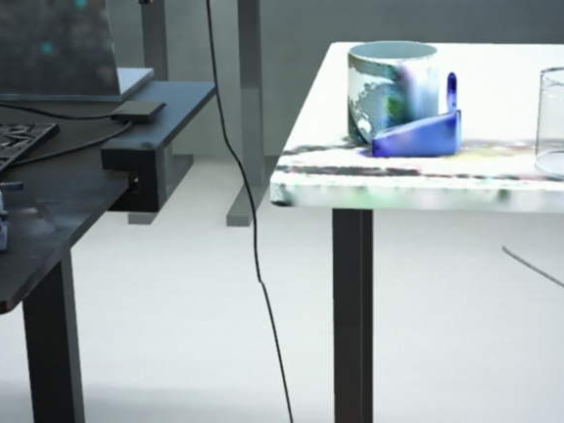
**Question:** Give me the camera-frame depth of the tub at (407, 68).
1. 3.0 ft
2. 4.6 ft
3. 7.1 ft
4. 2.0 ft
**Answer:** 2. 4.6 ft

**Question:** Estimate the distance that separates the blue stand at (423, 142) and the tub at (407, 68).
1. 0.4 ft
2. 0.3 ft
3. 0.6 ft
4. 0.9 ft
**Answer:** 2. 0.3 ft

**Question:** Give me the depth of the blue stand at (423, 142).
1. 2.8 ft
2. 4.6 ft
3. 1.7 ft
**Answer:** 2. 4.6 ft

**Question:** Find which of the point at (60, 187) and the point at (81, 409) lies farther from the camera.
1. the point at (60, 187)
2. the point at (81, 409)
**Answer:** 2. the point at (81, 409)

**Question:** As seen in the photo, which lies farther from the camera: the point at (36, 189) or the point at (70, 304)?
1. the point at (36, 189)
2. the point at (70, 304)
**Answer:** 2. the point at (70, 304)

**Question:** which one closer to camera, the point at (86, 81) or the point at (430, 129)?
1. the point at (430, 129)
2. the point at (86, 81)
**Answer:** 1. the point at (430, 129)

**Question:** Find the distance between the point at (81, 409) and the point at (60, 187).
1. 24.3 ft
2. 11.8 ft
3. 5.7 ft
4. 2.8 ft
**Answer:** 4. 2.8 ft

